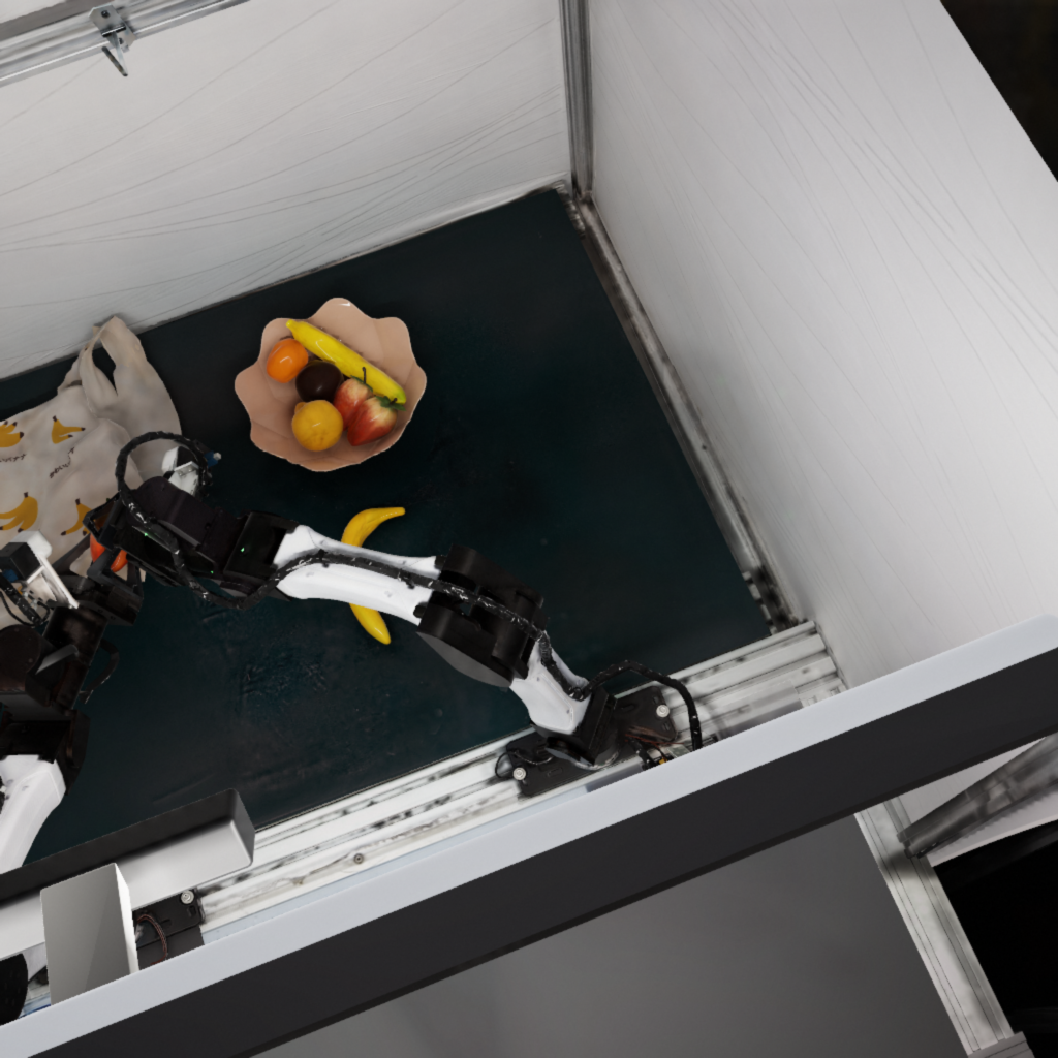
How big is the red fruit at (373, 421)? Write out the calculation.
True size ≈ 7.4 cm
Edges: (358, 446), (389, 398)
Size in pixels = √((389 − 358)² + (446 − 398)²) = 57 px
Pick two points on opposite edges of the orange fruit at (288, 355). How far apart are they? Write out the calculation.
True size ≈ 6.0 cm
Edges: (271, 377), (299, 343)
Size in pixels = √((299 − 271)² + (377 − 343)²) = 44 px
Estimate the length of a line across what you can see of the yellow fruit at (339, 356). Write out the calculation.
True size ≈ 18.3 cm
Edges: (288, 321), (405, 401)
Size in pixels = √((405 − 288)² + (401 − 321)²) = 142 px
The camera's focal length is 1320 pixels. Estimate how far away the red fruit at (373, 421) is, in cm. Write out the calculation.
Distance = focal length × true size / size in pixels = 1320 × 7.4 / 57 = 171.4 cm
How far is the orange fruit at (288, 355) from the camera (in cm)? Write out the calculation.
Distance = focal length × true size / size in pixels = 1320 × 6.0 / 44 = 180.0 cm
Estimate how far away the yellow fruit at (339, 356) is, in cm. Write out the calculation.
Distance = focal length × true size / size in pixels = 1320 × 18.3 / 142 = 170.1 cm
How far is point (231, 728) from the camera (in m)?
1.64
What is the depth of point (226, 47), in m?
1.48
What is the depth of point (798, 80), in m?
1.07
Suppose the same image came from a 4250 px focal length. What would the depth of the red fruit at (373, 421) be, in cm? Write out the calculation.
Distance = focal length × true size / size in pixels = 4250 × 7.4 / 57 = 551.8 cm
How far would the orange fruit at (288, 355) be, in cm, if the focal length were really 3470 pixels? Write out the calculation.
Distance = focal length × true size / size in pixels = 3470 × 6.0 / 44 = 473.2 cm
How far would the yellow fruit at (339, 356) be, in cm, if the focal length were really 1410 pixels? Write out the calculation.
Distance = focal length × true size / size in pixels = 1410 × 18.3 / 142 = 181.7 cm
